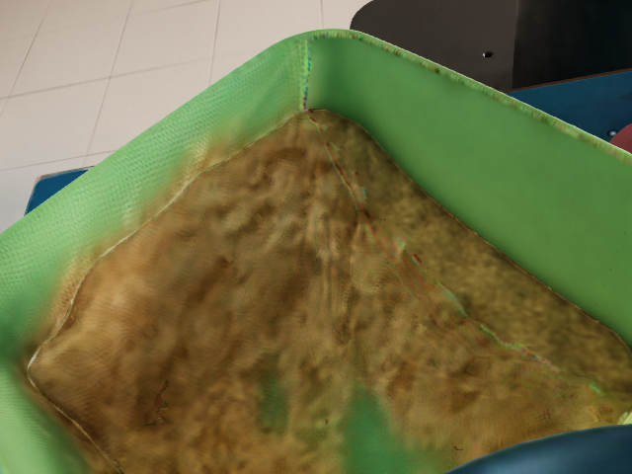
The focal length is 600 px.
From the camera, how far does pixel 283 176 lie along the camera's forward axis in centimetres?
17.3

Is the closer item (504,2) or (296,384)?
(296,384)

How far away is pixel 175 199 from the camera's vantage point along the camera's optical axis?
0.543ft

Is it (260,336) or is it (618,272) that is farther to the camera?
(260,336)

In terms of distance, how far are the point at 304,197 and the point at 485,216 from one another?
50 millimetres

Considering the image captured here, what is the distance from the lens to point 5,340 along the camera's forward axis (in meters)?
0.14

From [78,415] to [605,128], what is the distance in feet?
0.61

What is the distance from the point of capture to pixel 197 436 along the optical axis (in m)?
0.16

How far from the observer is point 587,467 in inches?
2.07

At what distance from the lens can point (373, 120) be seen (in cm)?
17.6

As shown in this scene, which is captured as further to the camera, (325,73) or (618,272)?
(325,73)

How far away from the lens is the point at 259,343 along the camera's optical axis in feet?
0.55

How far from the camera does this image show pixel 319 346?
16.5 cm

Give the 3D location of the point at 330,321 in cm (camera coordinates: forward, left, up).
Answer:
(16.7, -0.4, -2.3)

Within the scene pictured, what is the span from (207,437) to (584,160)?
0.11m

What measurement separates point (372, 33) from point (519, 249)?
29.84 inches

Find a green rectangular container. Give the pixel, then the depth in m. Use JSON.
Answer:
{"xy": [432, 127], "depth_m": 0.158}

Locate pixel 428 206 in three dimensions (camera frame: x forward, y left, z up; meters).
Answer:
(0.175, -0.033, 0.009)
